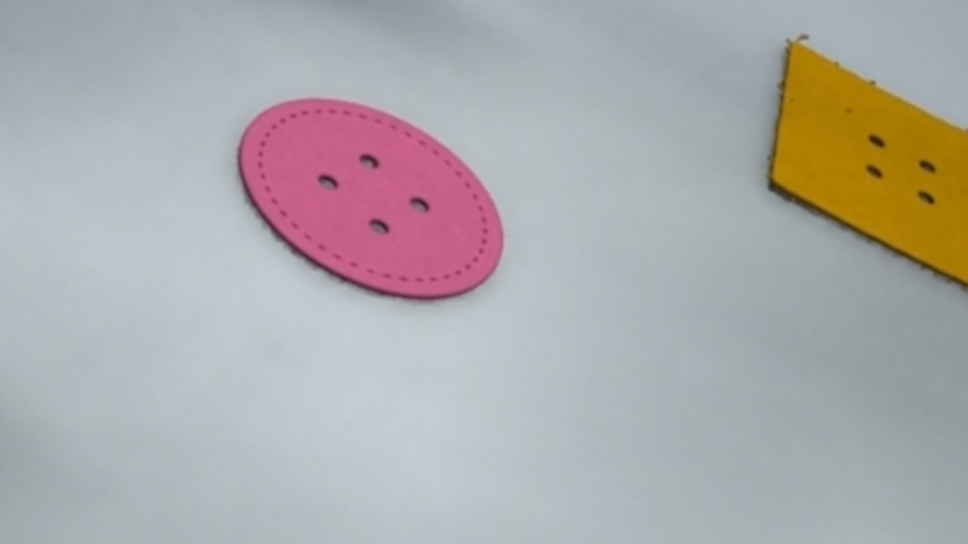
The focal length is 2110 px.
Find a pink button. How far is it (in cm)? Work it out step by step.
Pixel: (305, 216)
Edge pixels: (242, 135), (498, 263)
Span in pixels = sqrt((498 - 242)^2 + (263 - 135)^2) = 286 px
Physical span ≈ 8.1 cm
Depth = focal length * physical span / span in pixels = 2110 * 8.1 / 286 = 59.8 cm
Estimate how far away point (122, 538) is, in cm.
48.2
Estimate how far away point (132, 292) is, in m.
0.541
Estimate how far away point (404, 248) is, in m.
0.593
